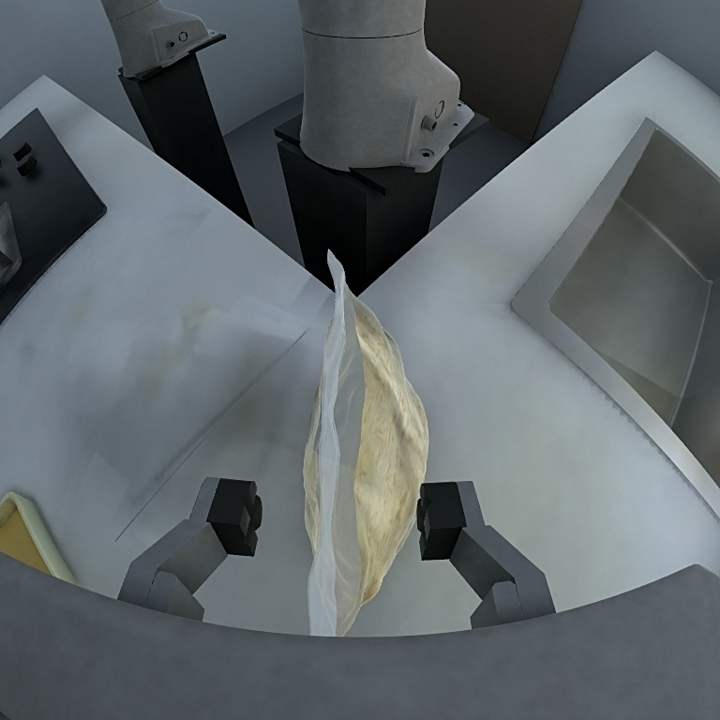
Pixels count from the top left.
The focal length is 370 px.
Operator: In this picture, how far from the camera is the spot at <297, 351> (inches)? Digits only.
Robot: 10.7
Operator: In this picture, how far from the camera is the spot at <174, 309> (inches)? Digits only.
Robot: 11.2
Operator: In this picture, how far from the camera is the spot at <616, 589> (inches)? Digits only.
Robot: 7.8
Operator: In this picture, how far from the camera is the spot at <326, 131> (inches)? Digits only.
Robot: 12.1
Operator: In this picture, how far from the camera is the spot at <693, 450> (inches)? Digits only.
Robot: 13.2
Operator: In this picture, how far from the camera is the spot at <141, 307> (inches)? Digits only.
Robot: 11.3
